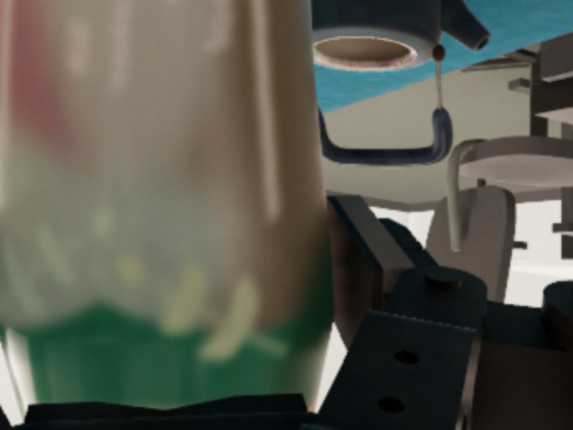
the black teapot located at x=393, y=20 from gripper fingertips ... 266 mm
